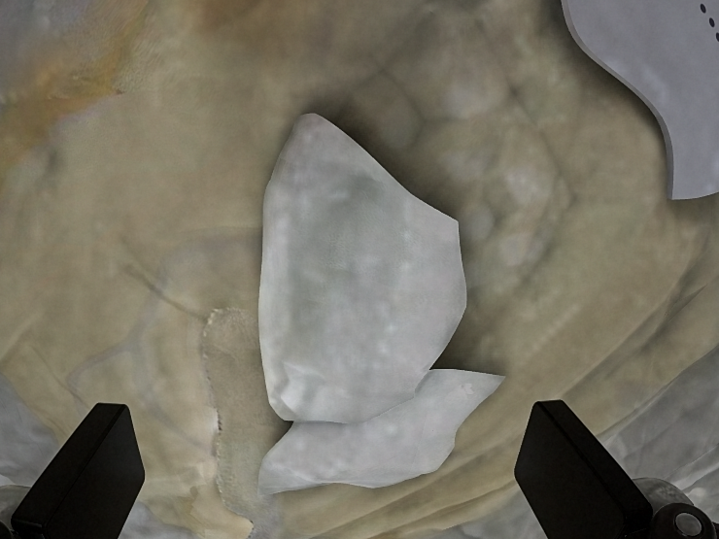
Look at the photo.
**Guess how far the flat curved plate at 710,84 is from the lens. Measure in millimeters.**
Approximately 151 mm.

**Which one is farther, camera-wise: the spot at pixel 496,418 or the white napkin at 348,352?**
The spot at pixel 496,418 is the more distant one.

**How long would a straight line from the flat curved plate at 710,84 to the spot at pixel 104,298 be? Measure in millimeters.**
That's roughly 309 mm.

